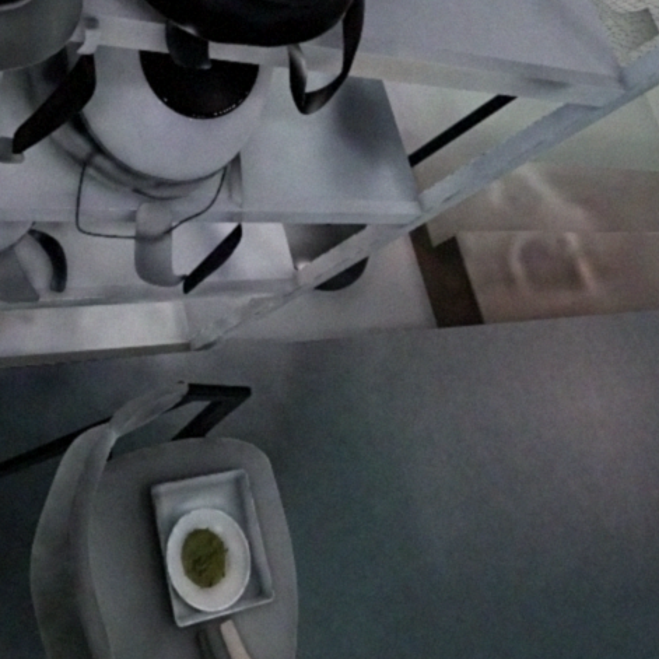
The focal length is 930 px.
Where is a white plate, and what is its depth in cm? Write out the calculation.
Location: (213, 596)
Endpoints: (208, 508), (208, 611)
Size in pixels = 611 - 508 = 103 px
Physical size: about 15.0 cm
Distance = focal length * physical size / size in pixels = 930 * 15.0 / 103 = 135.4 cm
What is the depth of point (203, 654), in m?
1.388
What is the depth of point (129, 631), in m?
1.350
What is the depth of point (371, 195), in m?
1.583
